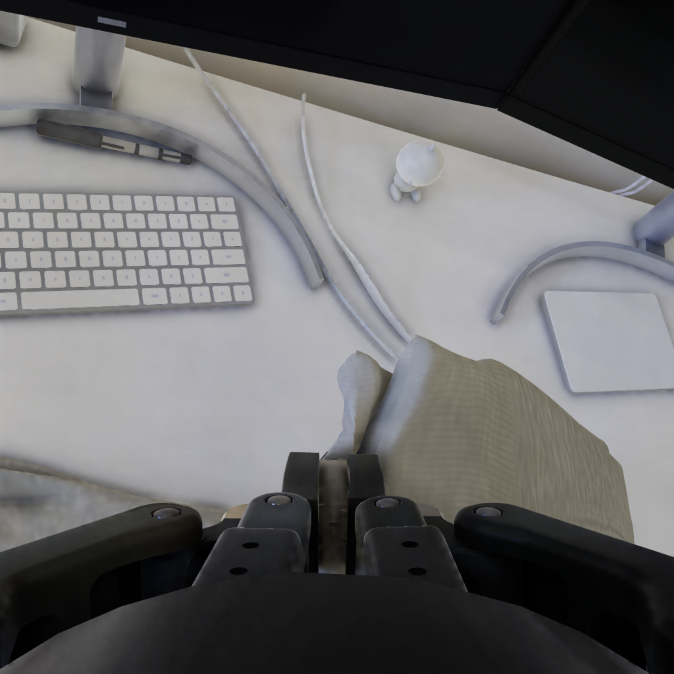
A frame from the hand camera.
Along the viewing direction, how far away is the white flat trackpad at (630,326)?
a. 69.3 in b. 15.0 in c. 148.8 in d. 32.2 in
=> d.
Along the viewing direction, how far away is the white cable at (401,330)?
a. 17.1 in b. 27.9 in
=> b.
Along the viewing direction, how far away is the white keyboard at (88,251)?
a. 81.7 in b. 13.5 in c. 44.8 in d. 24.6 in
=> d.
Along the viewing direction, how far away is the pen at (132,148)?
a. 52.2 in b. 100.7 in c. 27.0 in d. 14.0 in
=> c.
